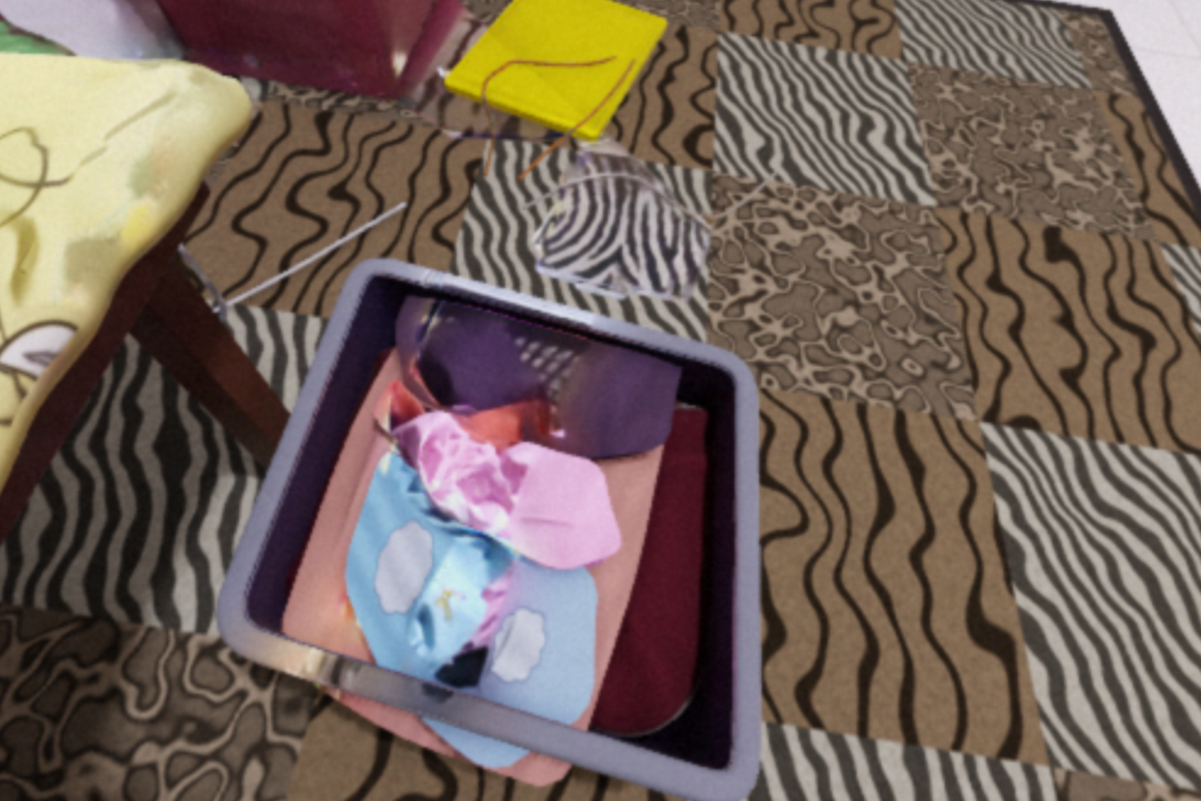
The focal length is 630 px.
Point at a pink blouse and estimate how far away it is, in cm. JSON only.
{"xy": [526, 496], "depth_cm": 49.4}
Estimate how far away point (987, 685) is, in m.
0.690
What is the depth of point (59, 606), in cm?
65.6
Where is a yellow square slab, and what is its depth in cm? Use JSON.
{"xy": [626, 30], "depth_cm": 120.7}
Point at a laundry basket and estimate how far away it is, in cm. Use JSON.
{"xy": [665, 760], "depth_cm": 43.5}
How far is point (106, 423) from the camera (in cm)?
75.8
